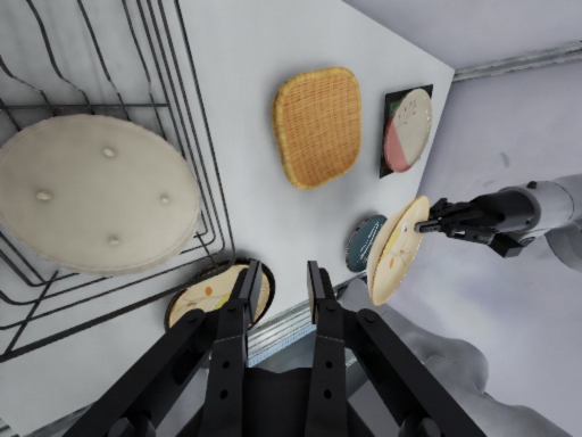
end effector centering move for the dark round plate at pixel x=271, y=281: Left 0.04 metres / down 0.23 metres.
the cream bird plate at pixel x=402, y=242 range from camera: 0.38 metres.
fingertip-to-square wicker plate at pixel x=325, y=121 distance: 0.35 metres.
remaining stroke from the fingertips to the dark round plate at pixel x=271, y=281: 0.24 metres.
hand lateral shift for the cream bird plate at pixel x=402, y=242: Right 0.23 metres.
